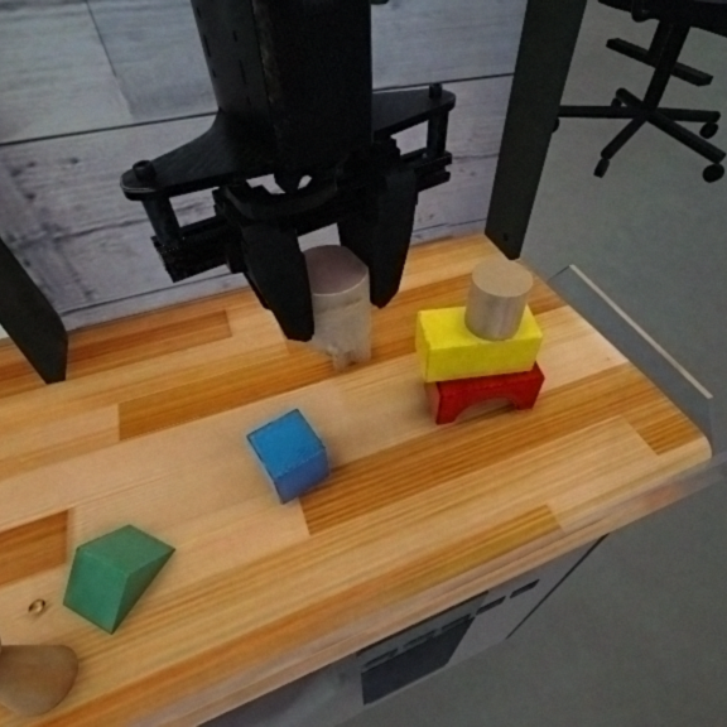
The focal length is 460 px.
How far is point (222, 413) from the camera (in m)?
0.273
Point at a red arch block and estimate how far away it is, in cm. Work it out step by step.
Position in the image: (456, 391)
Endpoints: (429, 403), (542, 383)
Apparent size = √((542 − 429)² + (403 − 383)²) = 115 px
True size ≈ 6.4 cm
Depth = focal length × true size / apparent size = 460 × 6.4 / 115 = 25.6 cm
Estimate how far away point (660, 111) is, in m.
1.636
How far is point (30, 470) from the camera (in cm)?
24.8
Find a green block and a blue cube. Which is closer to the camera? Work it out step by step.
Green block: at (99, 577), depth ≈ 19.9 cm
Blue cube: at (290, 437), depth ≈ 23.0 cm
Compare the depths: 19.9 < 23.0
Closer: green block
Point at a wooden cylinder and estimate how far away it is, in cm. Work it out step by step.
Position in the image: (333, 336)
Endpoints: (336, 244), (336, 354)
Apparent size = 354 − 244 = 110 px
True size ≈ 4.1 cm
Depth = focal length × true size / apparent size = 460 × 4.1 / 110 = 17.1 cm
